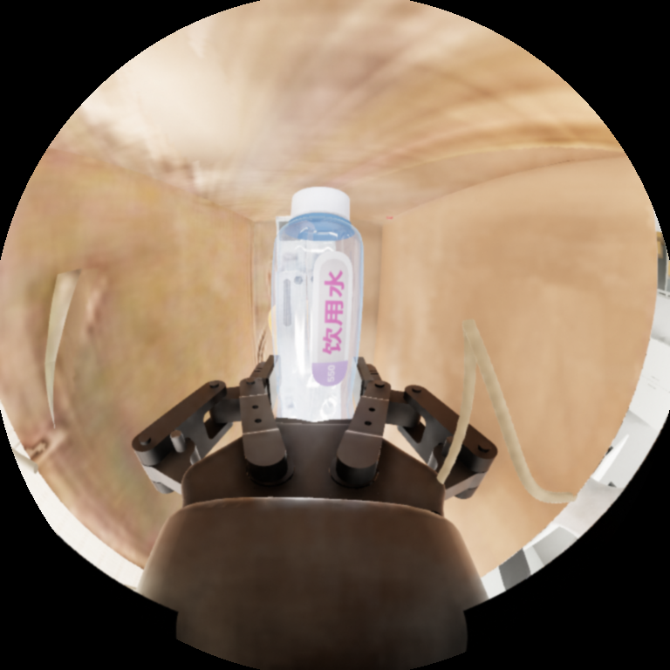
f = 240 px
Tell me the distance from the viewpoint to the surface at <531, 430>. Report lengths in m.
0.055

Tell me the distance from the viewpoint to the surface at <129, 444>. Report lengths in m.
0.064

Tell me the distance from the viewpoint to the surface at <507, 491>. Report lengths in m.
0.055

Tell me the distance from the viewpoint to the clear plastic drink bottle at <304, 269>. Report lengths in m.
0.111

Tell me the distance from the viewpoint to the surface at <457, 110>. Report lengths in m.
0.031

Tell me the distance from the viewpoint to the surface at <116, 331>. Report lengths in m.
0.063

